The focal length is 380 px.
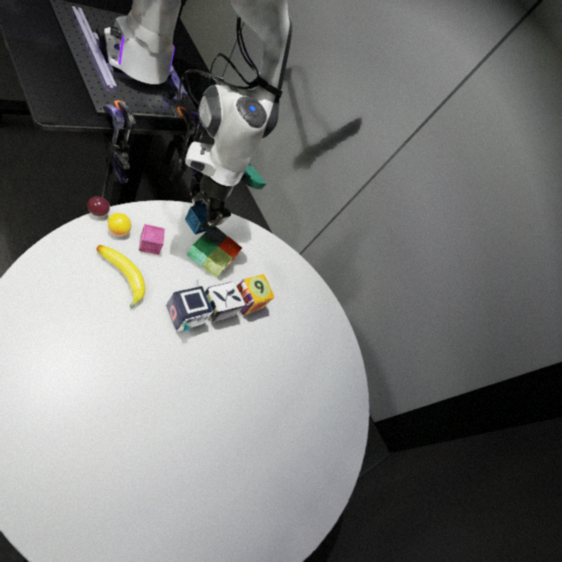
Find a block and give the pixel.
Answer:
(187, 307)

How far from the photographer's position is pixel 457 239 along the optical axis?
147.3 cm

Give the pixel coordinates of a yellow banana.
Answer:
(116, 258)

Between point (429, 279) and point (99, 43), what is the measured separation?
1.421 m

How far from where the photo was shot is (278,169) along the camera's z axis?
2.173 metres

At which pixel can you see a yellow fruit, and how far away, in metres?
(116, 225), 0.979 metres

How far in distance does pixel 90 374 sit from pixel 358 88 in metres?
1.533

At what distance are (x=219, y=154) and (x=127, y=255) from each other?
0.386m

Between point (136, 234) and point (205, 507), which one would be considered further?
point (136, 234)

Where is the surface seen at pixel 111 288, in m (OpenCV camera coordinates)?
(-0.415, 0.018, 0.943)

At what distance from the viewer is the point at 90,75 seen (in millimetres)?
1050

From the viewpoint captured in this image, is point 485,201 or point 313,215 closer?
point 485,201

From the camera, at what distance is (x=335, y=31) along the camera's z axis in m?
1.697

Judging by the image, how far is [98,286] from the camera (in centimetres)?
92.9

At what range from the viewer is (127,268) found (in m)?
0.951

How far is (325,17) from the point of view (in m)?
1.724

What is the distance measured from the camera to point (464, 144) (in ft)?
4.533

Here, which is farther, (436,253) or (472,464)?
(436,253)

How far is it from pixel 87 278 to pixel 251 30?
183.8cm

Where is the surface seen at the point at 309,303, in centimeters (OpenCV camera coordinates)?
(9.1, 7.2, 122.7)
